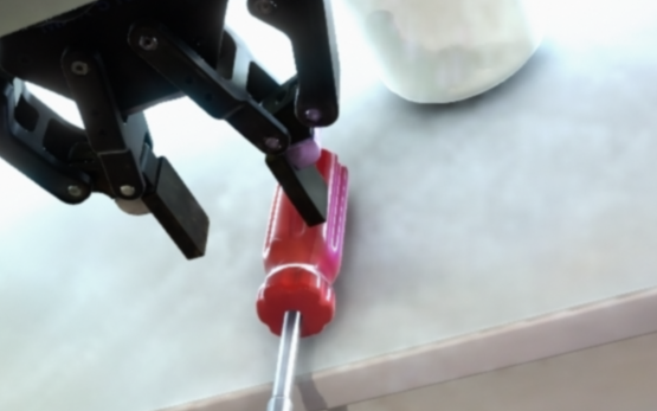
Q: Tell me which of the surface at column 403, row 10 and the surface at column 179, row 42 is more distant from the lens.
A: The surface at column 403, row 10
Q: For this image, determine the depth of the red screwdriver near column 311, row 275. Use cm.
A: Around 38.4 cm
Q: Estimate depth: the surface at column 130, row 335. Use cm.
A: Around 45.0 cm
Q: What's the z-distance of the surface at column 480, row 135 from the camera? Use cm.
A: Around 44.7 cm
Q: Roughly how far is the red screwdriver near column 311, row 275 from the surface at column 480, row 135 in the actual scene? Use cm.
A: Around 10.8 cm
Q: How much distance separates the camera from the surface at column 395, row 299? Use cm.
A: Around 39.3 cm
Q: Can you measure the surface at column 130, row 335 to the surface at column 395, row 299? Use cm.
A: Around 12.3 cm
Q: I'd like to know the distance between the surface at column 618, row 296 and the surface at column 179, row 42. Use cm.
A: Around 16.2 cm
